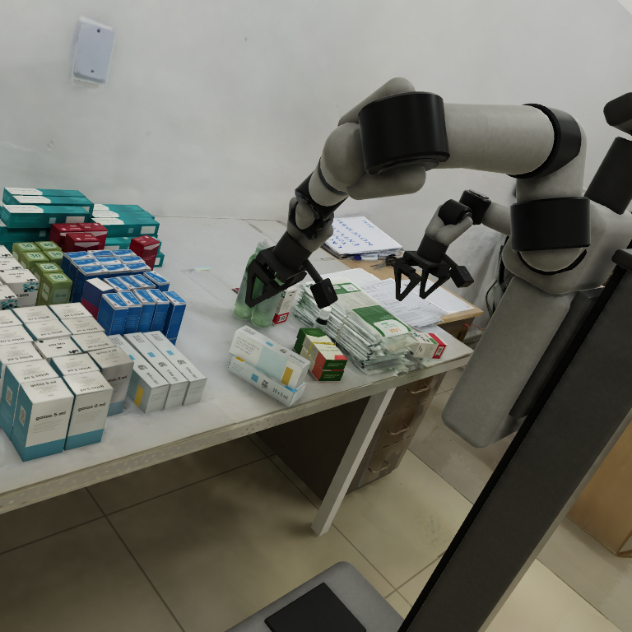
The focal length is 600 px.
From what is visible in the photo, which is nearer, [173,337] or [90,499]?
[173,337]

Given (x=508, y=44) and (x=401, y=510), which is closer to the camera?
(x=401, y=510)

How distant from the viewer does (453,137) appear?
23.90 inches

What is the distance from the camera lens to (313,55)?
1.72 meters

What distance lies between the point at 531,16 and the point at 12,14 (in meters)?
1.96

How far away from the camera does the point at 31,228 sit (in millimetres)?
1111

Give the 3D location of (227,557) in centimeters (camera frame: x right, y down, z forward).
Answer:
(-24.9, 67.9, 168.2)

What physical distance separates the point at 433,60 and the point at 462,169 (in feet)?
2.07

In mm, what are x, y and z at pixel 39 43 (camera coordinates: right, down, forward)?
(-565, -556, 1220)

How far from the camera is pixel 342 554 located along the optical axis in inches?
72.36

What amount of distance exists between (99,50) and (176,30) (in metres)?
0.20

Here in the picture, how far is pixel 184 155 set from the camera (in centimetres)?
160.3

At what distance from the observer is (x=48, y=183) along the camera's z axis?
1389 mm

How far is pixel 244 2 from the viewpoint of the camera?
1.49m

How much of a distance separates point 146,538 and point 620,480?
1.74 m

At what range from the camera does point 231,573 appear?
1.64 m

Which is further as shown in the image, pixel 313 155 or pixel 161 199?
pixel 313 155
